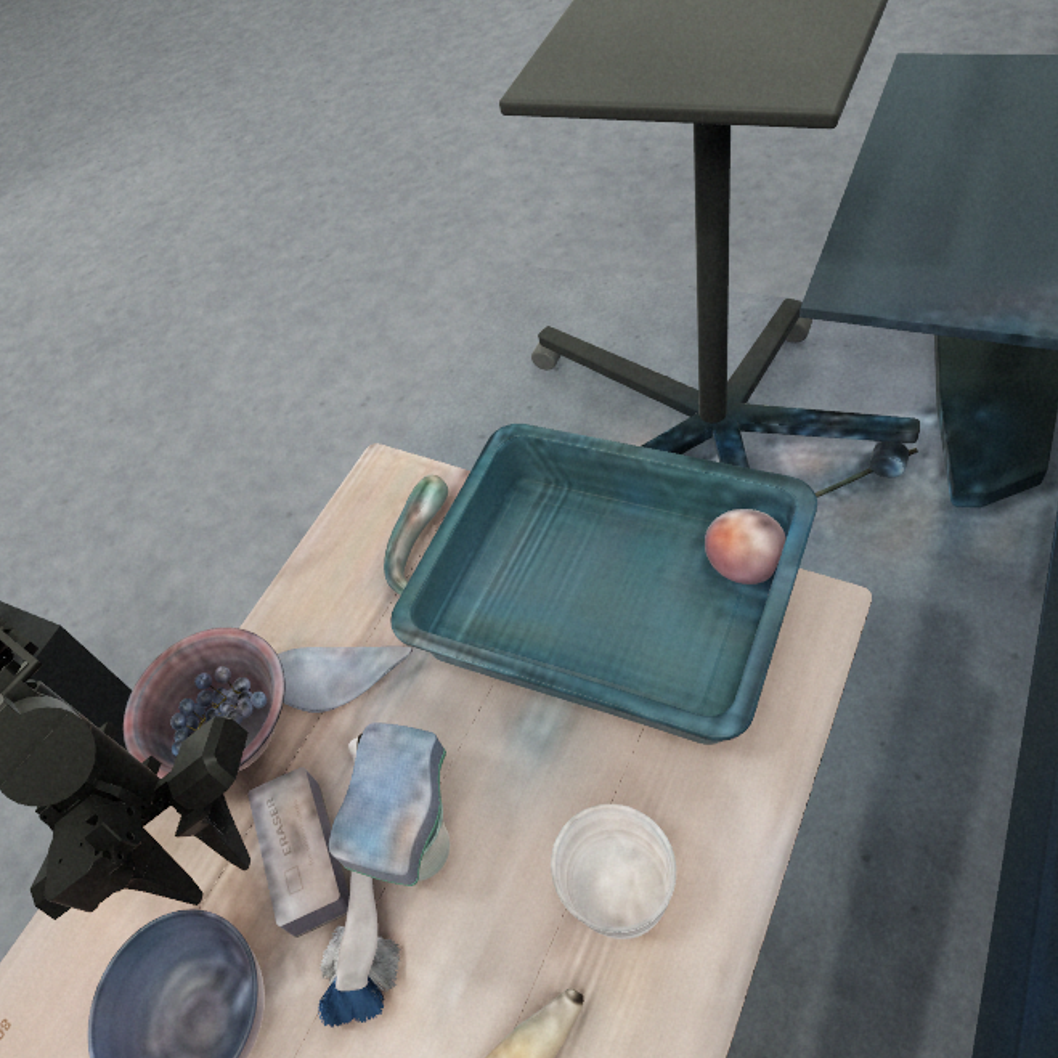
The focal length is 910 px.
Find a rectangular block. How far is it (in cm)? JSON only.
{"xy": [304, 901], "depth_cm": 76.6}
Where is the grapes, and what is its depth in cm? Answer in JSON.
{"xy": [225, 702], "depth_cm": 92.7}
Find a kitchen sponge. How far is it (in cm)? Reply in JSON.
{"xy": [373, 829], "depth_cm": 71.1}
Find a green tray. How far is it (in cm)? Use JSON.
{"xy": [545, 557], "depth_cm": 96.4}
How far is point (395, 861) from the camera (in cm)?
69.1
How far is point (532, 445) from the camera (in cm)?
99.1
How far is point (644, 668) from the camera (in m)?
0.861
